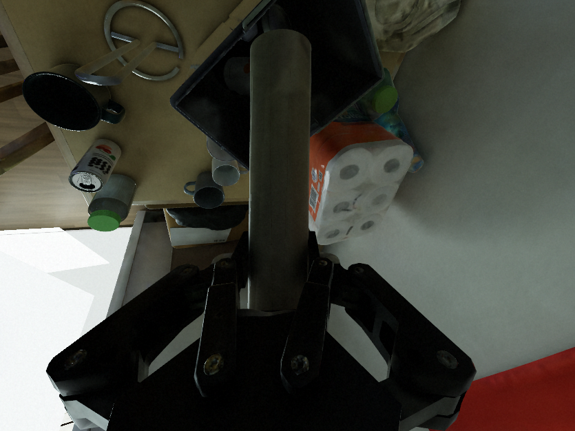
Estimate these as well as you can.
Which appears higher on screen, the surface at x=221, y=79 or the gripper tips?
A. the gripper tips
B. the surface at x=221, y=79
B

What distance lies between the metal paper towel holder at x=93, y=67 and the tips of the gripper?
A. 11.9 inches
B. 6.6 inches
A

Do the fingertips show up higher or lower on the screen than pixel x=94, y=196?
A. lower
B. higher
A

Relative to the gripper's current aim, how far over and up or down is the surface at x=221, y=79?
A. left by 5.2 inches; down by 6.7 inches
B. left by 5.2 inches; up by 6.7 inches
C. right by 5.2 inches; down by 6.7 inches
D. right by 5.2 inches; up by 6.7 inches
B

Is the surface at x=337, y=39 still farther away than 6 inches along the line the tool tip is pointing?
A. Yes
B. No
A

